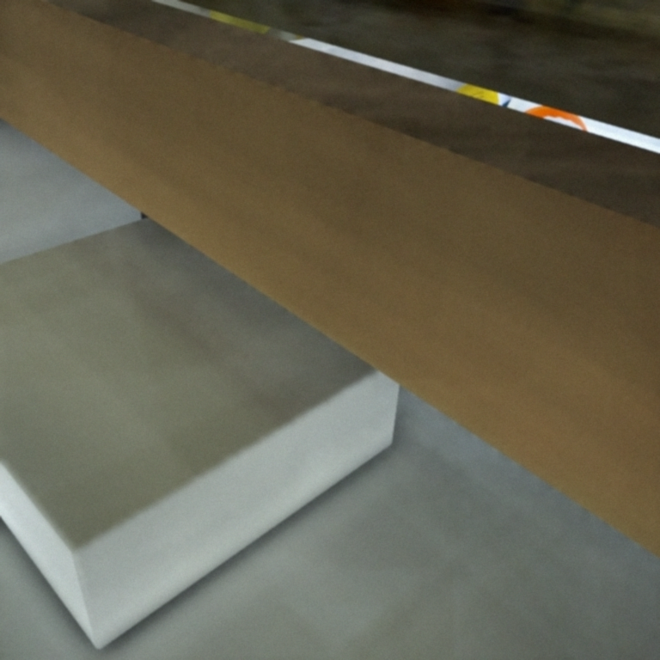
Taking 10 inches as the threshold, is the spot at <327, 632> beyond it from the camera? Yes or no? No.
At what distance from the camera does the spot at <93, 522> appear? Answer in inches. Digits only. 4.1
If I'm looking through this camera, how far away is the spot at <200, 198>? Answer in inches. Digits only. 4.4
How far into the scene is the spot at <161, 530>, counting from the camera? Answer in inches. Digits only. 4.4
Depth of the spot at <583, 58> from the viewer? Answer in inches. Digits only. 4.0
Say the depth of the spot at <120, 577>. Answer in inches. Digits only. 4.3
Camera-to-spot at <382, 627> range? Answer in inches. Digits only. 4.8
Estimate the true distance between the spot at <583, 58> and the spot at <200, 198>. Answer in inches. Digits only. 2.4
